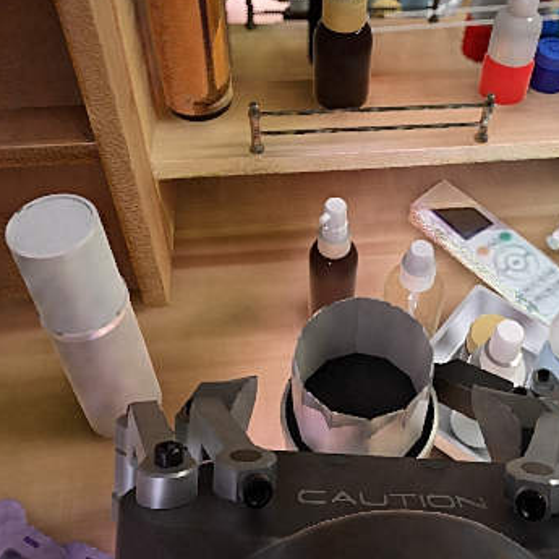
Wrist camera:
In the actual world, the red-based bottle at x=506, y=39 is how far from pixel x=473, y=209, in centimetres? Digits only. -> 14.3
Quick one: depth of pixel x=204, y=276, in centimetres? Digits only. -> 53.2
Now determine: pixel x=21, y=83 or pixel x=229, y=136, which is farther from the camera? -> pixel x=229, y=136
Next: the tall white bottle at x=119, y=375 or pixel x=548, y=230, which is closer to the camera? -> tall white bottle at x=119, y=375
